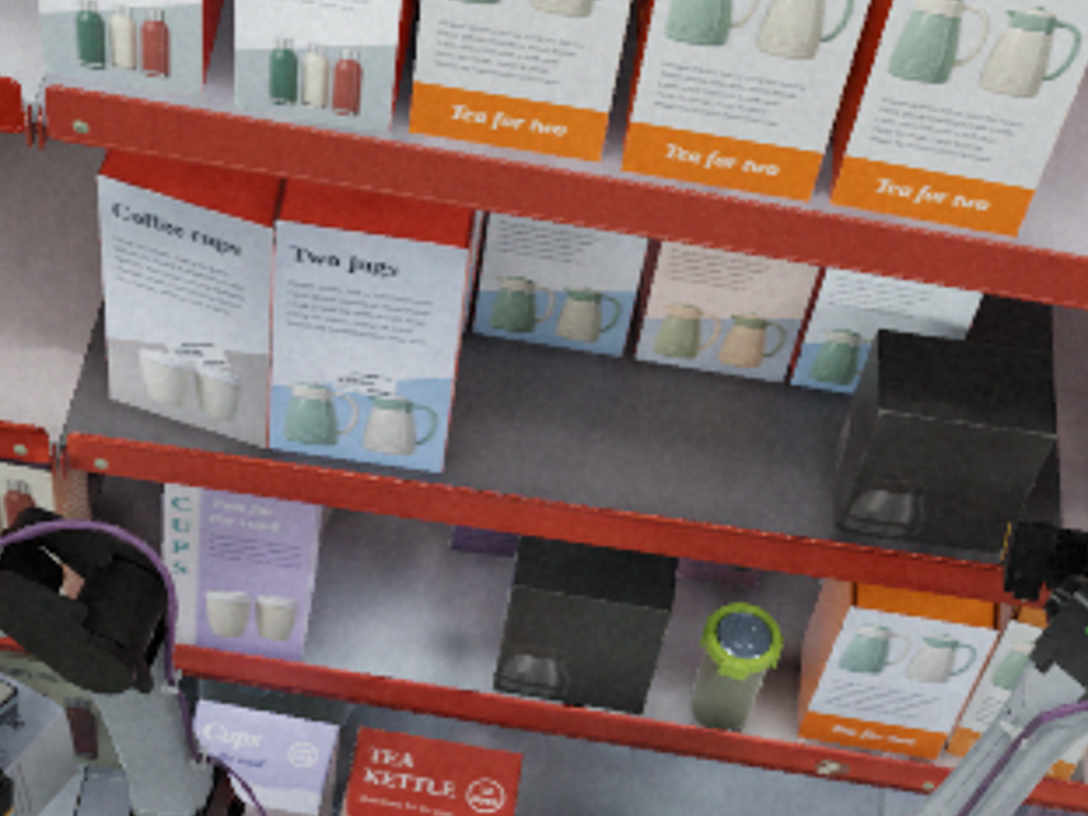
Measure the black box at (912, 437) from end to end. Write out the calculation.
Real span ~ 18.1 cm
Edge pixels: (840, 427), (1045, 456)
Apparent span = sqrt((1045 - 840)**2 + (456 - 427)**2) = 207 px
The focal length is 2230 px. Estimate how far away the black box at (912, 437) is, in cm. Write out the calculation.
Depth = focal length * real span / apparent span = 2230 * 18.1 / 207 = 195.0 cm
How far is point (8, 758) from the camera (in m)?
1.95
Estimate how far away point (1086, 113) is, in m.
1.70
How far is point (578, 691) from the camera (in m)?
2.10
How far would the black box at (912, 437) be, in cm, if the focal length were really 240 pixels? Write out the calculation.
Depth = focal length * real span / apparent span = 240 * 18.1 / 207 = 21.0 cm
